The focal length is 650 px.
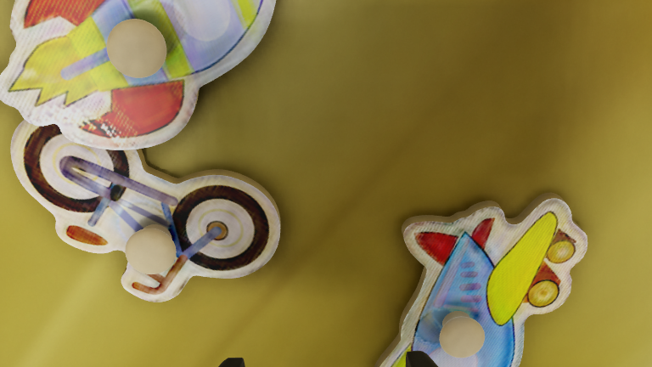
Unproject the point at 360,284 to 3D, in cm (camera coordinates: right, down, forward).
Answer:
(0.9, 2.7, 17.6)

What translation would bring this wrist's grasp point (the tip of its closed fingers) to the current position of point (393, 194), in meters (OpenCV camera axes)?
(0.017, -0.031, 0.056)

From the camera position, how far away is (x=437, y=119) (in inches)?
6.17

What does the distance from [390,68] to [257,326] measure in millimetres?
81

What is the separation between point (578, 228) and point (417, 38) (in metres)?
0.066

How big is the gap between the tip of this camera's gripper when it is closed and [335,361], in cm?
8.1

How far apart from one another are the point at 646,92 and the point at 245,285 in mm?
112

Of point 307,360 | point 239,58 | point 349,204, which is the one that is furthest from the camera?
point 307,360

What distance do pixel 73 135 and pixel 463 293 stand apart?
10.7cm

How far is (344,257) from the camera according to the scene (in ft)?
0.566

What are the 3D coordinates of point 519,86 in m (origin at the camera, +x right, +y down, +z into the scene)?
(0.046, -0.023, 0.154)

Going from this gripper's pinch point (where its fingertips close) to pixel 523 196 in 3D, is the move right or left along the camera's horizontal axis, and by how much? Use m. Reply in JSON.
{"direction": "right", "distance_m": 0.051}

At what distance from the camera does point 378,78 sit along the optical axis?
0.152 metres

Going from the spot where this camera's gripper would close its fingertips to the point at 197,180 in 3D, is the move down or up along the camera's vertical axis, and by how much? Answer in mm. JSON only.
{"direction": "up", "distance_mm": 34}

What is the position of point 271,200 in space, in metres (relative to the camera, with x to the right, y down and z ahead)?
(-0.014, 0.004, 0.161)

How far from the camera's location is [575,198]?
0.168 m

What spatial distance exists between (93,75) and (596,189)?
0.413 ft

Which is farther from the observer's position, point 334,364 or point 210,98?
point 334,364

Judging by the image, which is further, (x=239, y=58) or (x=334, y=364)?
(x=334, y=364)

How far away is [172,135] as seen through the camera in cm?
14.8

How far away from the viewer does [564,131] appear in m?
0.159

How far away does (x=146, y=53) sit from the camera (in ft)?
0.431

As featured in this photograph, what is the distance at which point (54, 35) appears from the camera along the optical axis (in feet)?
0.454

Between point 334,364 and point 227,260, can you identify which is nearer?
point 227,260

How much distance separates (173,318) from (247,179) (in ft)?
0.159

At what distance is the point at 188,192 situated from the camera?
15.8 cm

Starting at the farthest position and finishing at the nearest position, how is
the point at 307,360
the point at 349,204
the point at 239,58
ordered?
the point at 307,360 → the point at 349,204 → the point at 239,58
